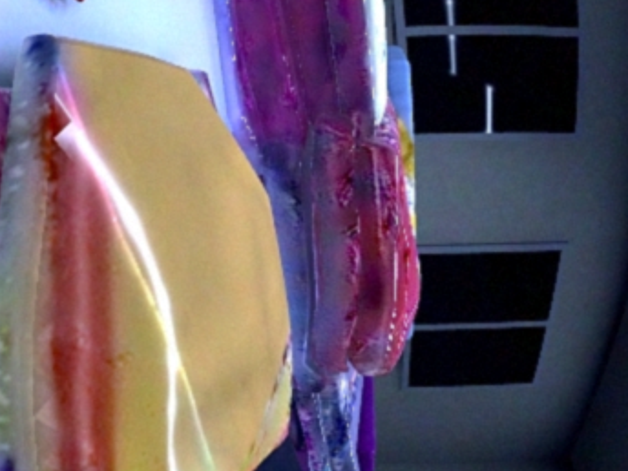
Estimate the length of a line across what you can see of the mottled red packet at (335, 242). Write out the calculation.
Physical span ≈ 5.7 cm
Edges: (314, 242), (359, 242)
Span in the image = 359 - 314 = 45 px
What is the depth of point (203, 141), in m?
0.30
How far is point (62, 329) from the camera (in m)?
0.18
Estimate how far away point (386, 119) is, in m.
0.62
